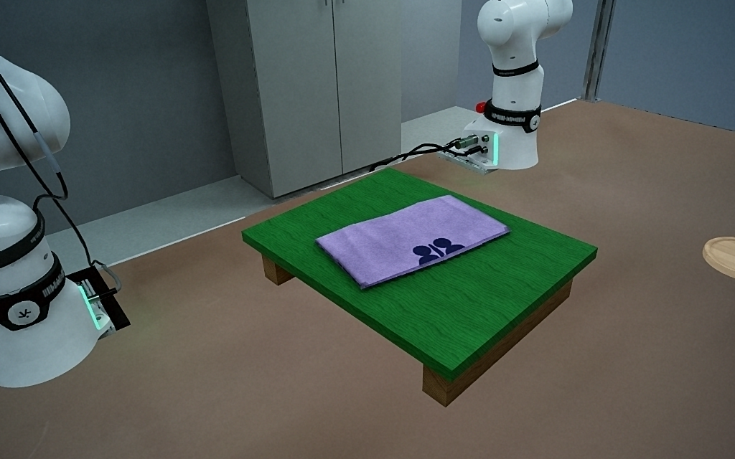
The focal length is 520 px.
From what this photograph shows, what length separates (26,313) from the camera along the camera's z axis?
2.157 feet

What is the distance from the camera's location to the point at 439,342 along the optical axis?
63.2 centimetres

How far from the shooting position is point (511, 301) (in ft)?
2.280

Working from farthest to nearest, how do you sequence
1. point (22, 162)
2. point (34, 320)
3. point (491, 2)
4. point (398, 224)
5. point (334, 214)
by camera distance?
point (491, 2), point (334, 214), point (398, 224), point (34, 320), point (22, 162)

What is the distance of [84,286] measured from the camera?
2.906 ft

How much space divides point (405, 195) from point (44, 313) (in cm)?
60.3

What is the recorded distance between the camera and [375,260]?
0.765m

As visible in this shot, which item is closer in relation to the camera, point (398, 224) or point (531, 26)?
point (398, 224)

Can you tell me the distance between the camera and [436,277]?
2.448 ft

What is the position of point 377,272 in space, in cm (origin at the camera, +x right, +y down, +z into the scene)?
(1.5, 6.1, 74.0)

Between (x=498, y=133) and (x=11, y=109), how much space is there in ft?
3.139

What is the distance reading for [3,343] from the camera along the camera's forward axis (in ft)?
2.196

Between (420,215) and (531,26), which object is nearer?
(420,215)

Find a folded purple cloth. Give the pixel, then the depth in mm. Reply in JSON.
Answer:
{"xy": [366, 249], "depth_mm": 792}

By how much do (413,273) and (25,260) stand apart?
19.96 inches

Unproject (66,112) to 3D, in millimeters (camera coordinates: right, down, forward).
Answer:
(-364, -142, 625)

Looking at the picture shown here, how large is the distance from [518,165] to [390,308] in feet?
2.261

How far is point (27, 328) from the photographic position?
67.1cm
